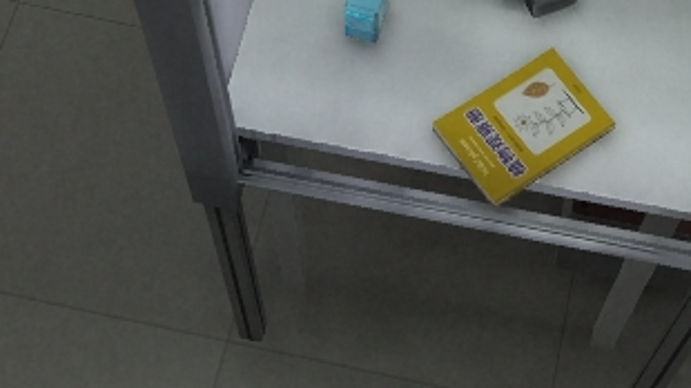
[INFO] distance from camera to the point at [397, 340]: 2.55 meters
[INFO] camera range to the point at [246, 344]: 2.55 meters
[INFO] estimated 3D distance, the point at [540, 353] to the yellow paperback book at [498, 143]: 0.77 meters
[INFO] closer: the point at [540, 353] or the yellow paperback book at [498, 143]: the yellow paperback book at [498, 143]
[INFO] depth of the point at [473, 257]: 2.61 meters
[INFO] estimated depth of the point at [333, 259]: 2.61 meters
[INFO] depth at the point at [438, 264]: 2.61 meters
